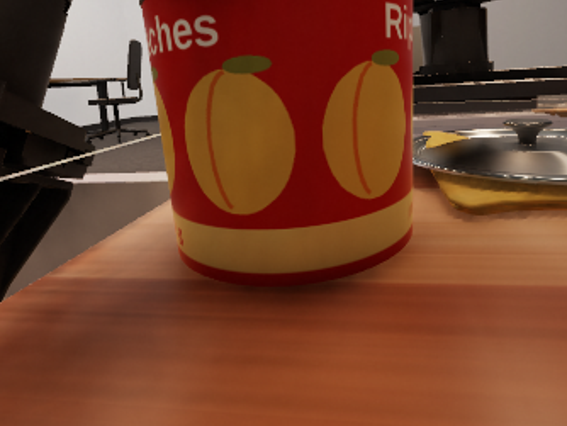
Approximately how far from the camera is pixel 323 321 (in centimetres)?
6.7

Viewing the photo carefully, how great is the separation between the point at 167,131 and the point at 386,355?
0.06 metres

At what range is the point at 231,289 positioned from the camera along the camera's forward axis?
0.259 ft

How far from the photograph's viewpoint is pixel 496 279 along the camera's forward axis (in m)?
0.07

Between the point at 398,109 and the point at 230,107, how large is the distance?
0.111 feet

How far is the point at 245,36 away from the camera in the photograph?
59 mm

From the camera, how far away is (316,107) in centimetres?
6.4

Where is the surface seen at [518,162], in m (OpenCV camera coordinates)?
(0.079, -0.019, 0.116)

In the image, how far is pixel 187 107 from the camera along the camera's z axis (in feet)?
0.23

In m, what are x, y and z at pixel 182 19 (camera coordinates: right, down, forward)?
(-0.017, -0.036, 0.063)

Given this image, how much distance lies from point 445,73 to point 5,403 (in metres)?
0.34

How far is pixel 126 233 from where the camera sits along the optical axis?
0.370 feet

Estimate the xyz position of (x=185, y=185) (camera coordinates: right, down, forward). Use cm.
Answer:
(-1.8, -0.8, 7.9)

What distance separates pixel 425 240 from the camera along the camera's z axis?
88 millimetres

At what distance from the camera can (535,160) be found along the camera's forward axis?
115 millimetres

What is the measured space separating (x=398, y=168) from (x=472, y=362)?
0.120ft
